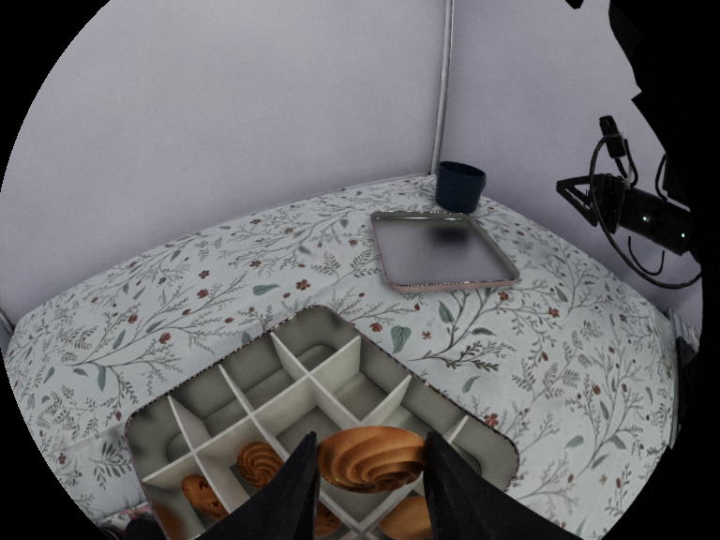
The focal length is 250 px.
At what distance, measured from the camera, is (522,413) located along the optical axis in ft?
0.530

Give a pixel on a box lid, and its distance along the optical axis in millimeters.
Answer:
[420, 250], 347 millimeters

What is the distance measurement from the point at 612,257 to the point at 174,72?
893mm

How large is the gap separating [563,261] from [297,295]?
17.19 inches

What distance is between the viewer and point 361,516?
0.356 ft

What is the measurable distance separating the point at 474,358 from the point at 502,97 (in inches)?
23.62

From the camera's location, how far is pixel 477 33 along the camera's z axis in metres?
0.391

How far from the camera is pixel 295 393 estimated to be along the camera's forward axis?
14.2 cm

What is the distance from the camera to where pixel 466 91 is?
515 mm

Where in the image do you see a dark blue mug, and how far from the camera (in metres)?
(459, 198), 0.429 metres

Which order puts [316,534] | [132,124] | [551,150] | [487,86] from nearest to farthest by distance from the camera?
[316,534] < [132,124] < [551,150] < [487,86]

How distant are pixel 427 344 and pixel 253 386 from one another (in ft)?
0.523

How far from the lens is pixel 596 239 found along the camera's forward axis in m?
0.383

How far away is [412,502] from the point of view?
9.5 centimetres

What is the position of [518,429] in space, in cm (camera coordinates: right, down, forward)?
(13.1, 13.2, 15.1)

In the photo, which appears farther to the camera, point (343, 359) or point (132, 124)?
point (132, 124)

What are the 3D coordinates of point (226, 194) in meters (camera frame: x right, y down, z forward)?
(-0.246, -0.139, 0.409)

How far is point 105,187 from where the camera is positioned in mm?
251

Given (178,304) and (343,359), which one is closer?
(343,359)

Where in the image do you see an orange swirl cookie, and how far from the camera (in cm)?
[358,453], 7.2 cm
